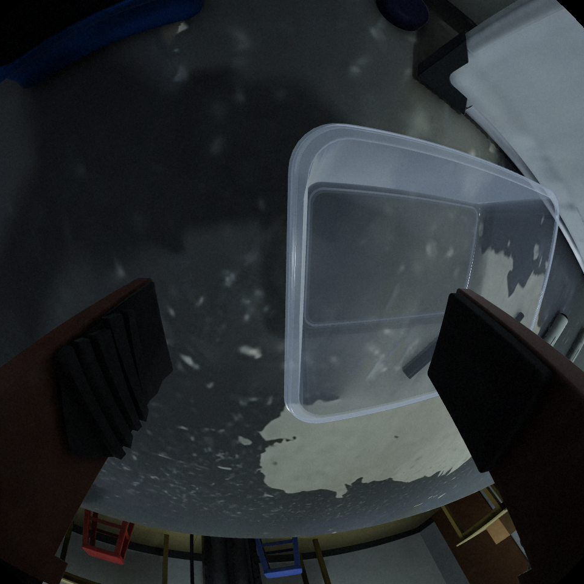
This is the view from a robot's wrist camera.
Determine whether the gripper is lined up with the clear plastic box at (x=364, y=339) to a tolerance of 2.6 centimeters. no
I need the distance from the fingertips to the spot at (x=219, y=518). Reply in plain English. I'd put it at 31.6 centimeters.
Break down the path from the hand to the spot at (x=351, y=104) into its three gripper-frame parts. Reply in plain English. 2.5 centimeters to the right, 8.3 centimeters up and 8.7 centimeters forward in the hand's frame.
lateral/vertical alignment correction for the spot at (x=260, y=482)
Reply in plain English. 3.4 centimeters to the left and 20.8 centimeters down should do it.
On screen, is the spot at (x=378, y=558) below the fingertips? Yes.
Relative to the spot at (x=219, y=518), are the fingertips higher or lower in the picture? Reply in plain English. The fingertips are higher in the picture.
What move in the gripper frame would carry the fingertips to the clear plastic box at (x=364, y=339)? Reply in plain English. The TCP reaches the clear plastic box at (x=364, y=339) after a tool-frame translation of 3.7 centimeters to the right, 4.8 centimeters down and 7.7 centimeters forward.
